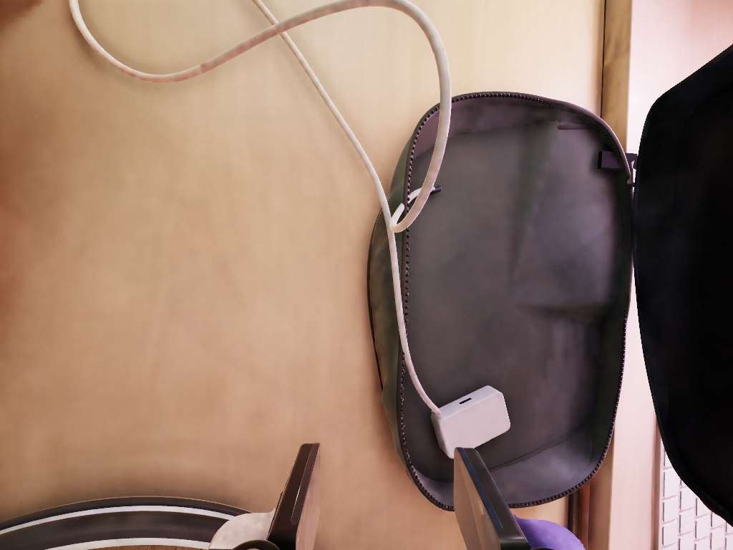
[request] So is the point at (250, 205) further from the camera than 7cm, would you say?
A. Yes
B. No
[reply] A
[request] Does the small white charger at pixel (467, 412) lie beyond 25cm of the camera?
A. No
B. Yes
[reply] A
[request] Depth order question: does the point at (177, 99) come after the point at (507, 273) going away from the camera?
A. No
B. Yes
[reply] A
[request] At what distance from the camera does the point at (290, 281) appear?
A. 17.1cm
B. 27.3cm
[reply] A
